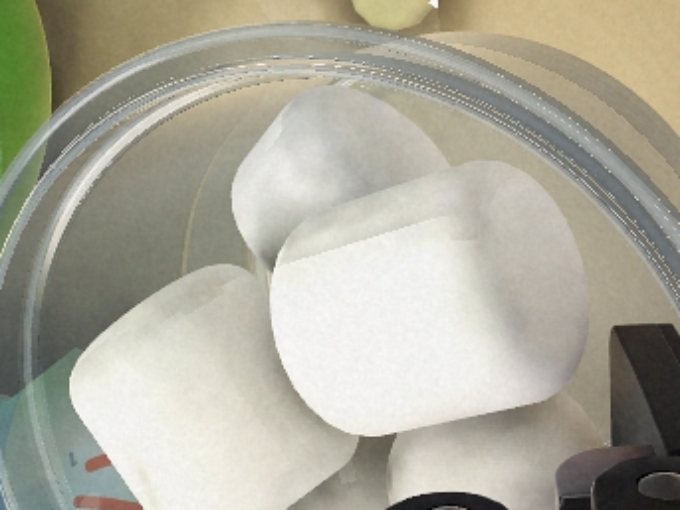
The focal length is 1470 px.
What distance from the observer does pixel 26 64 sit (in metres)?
0.321

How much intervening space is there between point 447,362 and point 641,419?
20mm

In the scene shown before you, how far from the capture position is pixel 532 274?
0.155 m

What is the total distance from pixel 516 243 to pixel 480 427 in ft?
0.081

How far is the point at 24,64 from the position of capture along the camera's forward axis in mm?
319

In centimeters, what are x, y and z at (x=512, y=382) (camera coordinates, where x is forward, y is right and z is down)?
(15.2, 1.8, 1.3)

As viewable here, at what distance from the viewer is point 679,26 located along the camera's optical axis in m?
0.300

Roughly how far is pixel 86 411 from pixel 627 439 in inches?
2.44

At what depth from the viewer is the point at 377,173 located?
0.177m

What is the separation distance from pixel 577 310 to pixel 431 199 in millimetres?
22

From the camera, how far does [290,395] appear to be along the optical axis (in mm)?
168

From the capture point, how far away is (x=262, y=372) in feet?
0.552

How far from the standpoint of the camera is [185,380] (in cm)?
16.6

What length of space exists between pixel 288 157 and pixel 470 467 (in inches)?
1.73

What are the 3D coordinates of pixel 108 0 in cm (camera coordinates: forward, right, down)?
(35.3, -5.6, -6.1)

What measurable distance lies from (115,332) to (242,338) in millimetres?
14

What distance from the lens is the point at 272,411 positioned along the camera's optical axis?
167mm

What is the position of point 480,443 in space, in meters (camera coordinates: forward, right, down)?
(0.165, 0.016, 0.021)
